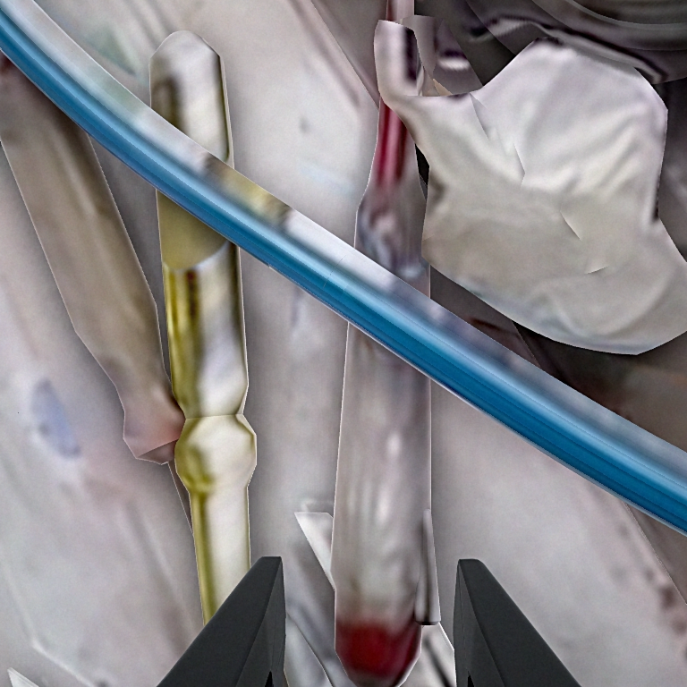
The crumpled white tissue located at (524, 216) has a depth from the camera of 12.4 cm.
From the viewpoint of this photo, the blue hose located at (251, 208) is 12.3 cm away.
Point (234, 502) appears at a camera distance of 13.1 cm.
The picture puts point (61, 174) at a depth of 13.4 cm.
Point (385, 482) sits 12.3 cm from the camera.
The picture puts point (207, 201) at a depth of 12.4 cm.
